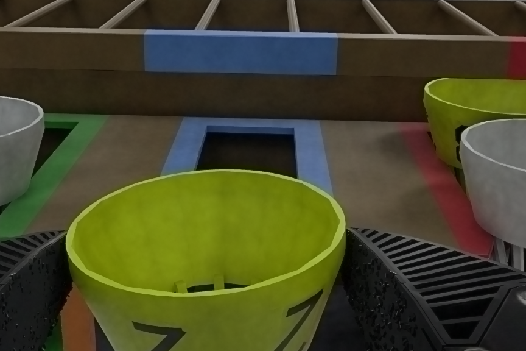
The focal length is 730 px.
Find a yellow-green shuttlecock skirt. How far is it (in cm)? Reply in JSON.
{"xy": [164, 242], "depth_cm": 20.2}
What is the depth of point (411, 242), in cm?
16.4
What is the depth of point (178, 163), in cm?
32.2
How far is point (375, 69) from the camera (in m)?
0.225
